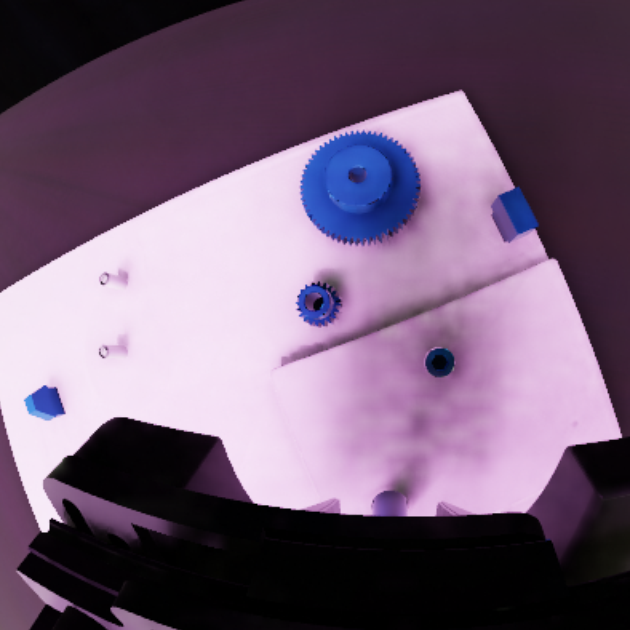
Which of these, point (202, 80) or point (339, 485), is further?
point (202, 80)

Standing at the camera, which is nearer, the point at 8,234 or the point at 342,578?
the point at 342,578

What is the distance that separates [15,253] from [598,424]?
40.0cm

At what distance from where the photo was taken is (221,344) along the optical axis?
21.2 centimetres

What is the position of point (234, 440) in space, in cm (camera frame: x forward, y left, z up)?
(20.7, 4.4, -6.7)

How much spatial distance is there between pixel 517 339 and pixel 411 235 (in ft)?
0.244

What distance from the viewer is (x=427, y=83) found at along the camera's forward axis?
20.7 centimetres

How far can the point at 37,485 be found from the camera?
23.3 centimetres

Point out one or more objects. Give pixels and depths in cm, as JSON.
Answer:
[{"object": "small blue toothed cylinder", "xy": [306, 307], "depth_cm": 18.3}, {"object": "blue gear disc", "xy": [370, 208], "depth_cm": 18.7}, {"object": "blue block", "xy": [506, 205], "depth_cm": 16.3}]

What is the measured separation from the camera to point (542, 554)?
31 millimetres

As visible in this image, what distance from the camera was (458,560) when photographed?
33 millimetres

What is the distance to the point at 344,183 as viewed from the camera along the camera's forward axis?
0.184m

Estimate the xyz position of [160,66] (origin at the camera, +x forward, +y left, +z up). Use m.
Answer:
(0.246, 0.124, 0.177)

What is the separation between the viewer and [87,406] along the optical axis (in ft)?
0.744

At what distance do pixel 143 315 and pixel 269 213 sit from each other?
95mm

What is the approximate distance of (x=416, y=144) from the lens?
0.199m

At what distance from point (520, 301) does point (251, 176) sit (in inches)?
6.20

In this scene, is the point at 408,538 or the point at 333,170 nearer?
the point at 408,538
